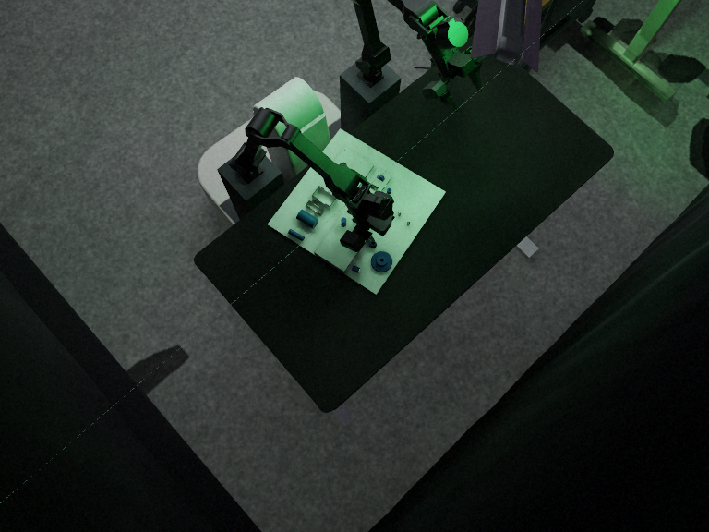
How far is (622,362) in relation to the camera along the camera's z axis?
4.188 feet

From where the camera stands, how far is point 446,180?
1.876 m

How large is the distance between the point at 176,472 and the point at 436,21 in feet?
6.165

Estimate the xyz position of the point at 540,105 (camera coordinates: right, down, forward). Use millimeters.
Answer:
(588, -507, 1956)

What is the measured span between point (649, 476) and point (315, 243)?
1237 millimetres

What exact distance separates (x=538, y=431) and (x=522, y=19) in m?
0.882

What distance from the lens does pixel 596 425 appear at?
1.046m

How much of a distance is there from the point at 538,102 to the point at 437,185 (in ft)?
1.441

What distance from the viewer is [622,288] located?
2247 mm

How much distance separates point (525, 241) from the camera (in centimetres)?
268.1

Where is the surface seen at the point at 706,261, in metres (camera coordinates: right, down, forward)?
(0.809, -0.010, 1.420)

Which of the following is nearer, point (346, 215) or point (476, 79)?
point (476, 79)

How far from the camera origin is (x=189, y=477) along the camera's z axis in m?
2.393

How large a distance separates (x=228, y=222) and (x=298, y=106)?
70.5cm

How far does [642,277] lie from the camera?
2054 mm

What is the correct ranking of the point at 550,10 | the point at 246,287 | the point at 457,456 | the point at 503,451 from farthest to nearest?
the point at 550,10
the point at 457,456
the point at 246,287
the point at 503,451

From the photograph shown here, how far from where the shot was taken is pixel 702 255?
1.523 m

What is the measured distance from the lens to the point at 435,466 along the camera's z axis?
2.347 meters

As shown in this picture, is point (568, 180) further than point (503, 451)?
Yes

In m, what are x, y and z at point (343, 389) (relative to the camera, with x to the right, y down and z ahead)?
(-0.029, 0.336, 1.686)

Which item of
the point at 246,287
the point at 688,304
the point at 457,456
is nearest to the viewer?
the point at 688,304

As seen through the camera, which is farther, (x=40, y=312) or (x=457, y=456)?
(x=40, y=312)

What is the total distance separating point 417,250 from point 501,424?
598 mm
